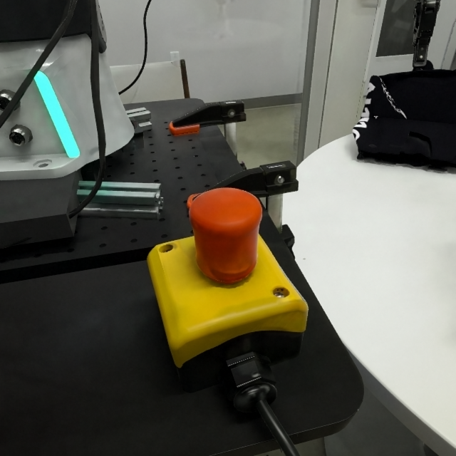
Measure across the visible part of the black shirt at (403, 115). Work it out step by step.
Actual size ≈ 17.5 cm
Opposite edges: (403, 72), (403, 163)
Apparent size = 163 − 72 = 91 px
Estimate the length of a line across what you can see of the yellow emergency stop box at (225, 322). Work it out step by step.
Actual size ≈ 7.5 cm
Opposite edges: (167, 338), (306, 301)
Apparent size = √((306 − 167)² + (338 − 301)²) = 144 px
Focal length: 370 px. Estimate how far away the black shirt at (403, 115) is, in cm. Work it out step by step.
Distance = focal length × actual size / apparent size = 370 × 17.5 / 91 = 71.2 cm
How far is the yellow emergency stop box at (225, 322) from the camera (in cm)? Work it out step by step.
Distance = focal length × actual size / apparent size = 370 × 7.5 / 144 = 19.3 cm
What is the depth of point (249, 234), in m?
0.179
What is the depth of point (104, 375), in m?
0.221
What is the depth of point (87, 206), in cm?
33.8
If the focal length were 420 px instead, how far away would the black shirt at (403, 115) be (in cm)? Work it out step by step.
Distance = focal length × actual size / apparent size = 420 × 17.5 / 91 = 80.8 cm
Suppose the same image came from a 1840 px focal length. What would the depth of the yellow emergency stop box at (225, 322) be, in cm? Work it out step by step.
Distance = focal length × actual size / apparent size = 1840 × 7.5 / 144 = 95.8 cm
